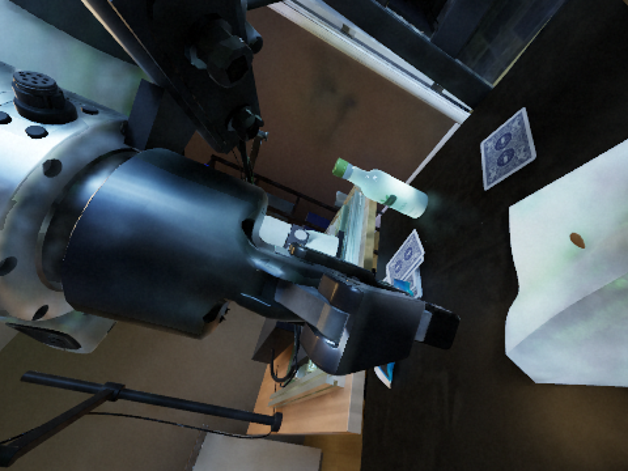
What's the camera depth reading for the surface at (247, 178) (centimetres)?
about 22.7 centimetres

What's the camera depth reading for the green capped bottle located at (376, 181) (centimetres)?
about 38.4 centimetres

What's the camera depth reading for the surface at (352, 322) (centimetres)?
about 7.3 centimetres

